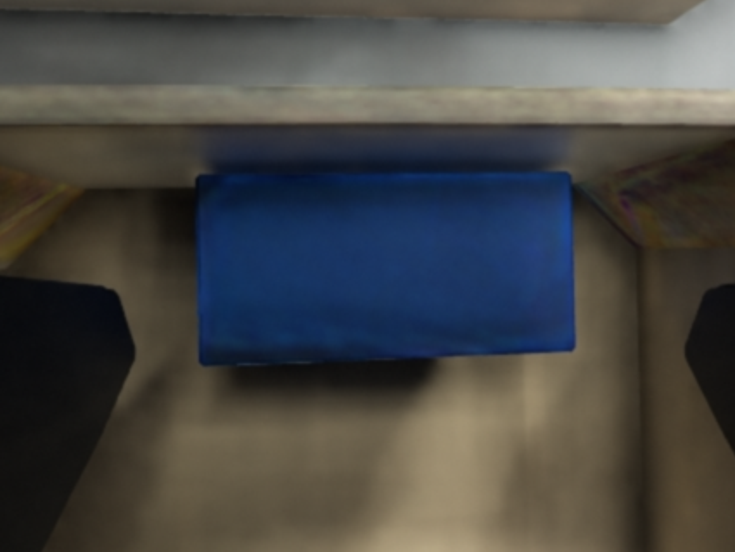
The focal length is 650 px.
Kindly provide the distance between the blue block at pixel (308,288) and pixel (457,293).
Close to 23 millimetres.
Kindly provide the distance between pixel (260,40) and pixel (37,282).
Close to 80 millimetres.
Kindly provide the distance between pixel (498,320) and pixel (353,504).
Close to 52 millimetres.
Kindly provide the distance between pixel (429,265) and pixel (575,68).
Close to 64 millimetres.
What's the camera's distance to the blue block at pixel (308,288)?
The blue block at pixel (308,288) sits about 99 millimetres away.
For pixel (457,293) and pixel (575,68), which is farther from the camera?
Pixel (575,68), I'd say.
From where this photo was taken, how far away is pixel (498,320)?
It's 101 millimetres away.
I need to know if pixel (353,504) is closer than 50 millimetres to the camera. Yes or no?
no
